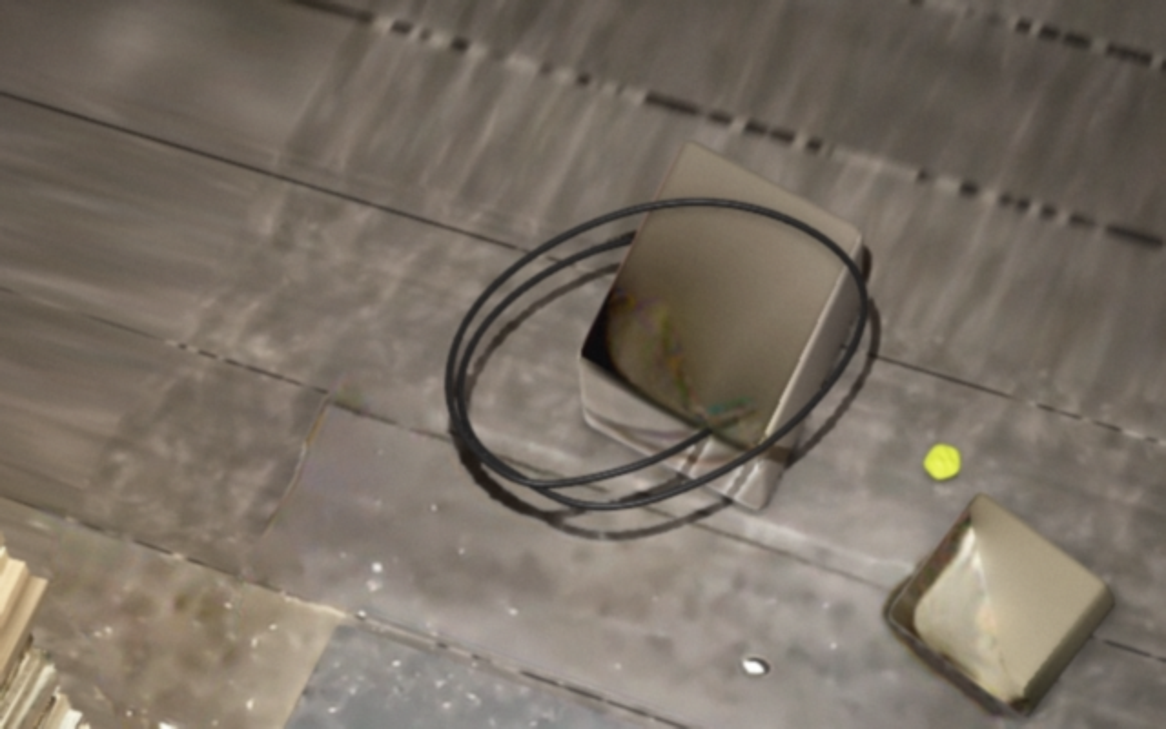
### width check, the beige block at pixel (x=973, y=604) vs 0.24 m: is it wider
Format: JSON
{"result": false}

